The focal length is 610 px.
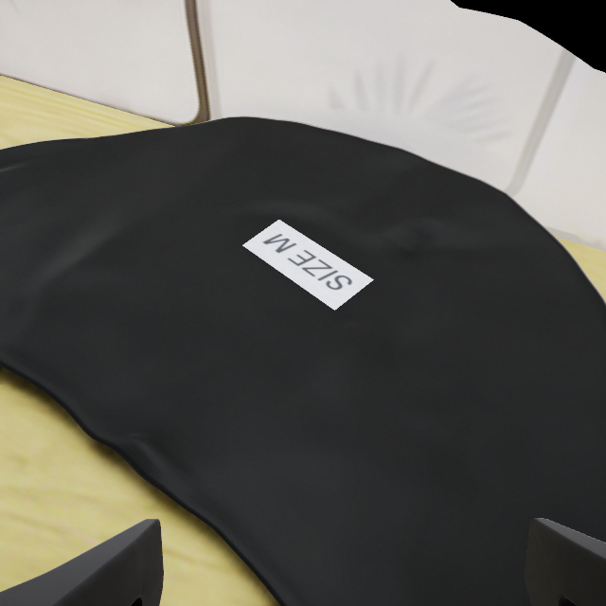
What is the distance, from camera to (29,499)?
8.56 inches

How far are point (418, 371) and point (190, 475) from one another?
0.099 m

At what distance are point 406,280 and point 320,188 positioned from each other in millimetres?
74

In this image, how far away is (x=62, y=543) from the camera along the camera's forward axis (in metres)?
0.208

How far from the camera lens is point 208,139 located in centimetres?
34.7

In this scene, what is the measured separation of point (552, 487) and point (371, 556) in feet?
0.243

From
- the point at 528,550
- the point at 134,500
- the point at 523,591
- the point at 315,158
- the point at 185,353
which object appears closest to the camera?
the point at 528,550

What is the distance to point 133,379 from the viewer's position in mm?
237

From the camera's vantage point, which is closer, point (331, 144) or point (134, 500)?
point (134, 500)

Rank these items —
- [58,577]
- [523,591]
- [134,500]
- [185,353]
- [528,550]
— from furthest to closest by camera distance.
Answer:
[185,353] > [134,500] > [523,591] > [528,550] > [58,577]

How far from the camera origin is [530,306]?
270mm

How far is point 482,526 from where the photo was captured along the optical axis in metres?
0.210

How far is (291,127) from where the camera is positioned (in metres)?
0.348

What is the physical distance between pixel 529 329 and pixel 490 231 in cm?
5.6

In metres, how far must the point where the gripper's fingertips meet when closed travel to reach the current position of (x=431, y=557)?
0.098

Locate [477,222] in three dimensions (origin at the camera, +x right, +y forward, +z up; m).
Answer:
(0.086, 0.297, 0.040)

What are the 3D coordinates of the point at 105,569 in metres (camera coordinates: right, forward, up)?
(-0.028, 0.085, -0.037)

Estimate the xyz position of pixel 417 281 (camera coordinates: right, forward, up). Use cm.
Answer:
(5.3, 28.2, 1.0)

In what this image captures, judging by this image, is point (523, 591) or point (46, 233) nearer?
point (523, 591)

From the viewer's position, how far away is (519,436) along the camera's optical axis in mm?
234

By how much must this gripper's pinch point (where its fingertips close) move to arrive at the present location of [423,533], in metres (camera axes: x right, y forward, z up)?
(0.033, 0.088, -0.031)

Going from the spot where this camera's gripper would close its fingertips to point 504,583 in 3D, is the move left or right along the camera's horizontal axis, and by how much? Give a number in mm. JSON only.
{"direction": "right", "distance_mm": 58}

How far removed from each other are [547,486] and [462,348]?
0.208 feet

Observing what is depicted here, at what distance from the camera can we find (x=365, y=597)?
0.620ft

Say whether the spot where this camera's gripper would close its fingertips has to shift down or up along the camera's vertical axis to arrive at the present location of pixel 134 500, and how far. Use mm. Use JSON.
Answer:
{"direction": "down", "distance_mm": 25}

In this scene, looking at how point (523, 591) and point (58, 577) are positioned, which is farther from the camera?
point (523, 591)
